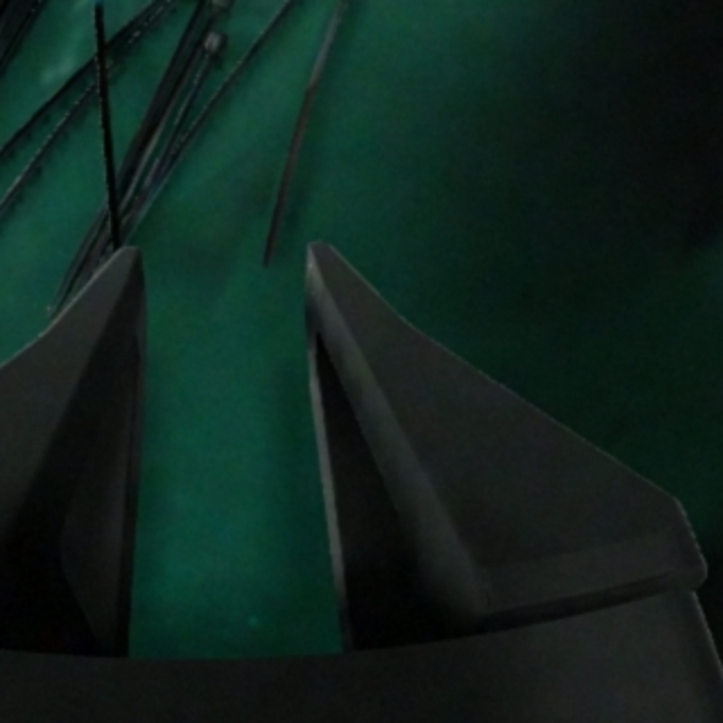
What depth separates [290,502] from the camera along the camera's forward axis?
0.552ft

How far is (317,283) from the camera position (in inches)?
4.12

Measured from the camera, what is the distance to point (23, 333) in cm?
14.5

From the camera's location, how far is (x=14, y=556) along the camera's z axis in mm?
50

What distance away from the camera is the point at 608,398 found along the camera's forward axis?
0.18m

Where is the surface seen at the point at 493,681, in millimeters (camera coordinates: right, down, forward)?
(9, 22, 46)

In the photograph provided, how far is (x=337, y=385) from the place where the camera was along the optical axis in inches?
4.32

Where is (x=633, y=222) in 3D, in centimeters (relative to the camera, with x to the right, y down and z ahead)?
(6.5, -2.9, 16.4)

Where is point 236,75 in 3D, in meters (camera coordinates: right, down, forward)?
(-0.024, -0.057, 0.135)

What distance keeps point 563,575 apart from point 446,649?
0.01m

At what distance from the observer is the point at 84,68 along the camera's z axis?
129 millimetres

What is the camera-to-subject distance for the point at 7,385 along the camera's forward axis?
68mm

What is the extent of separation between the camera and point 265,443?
0.16 m
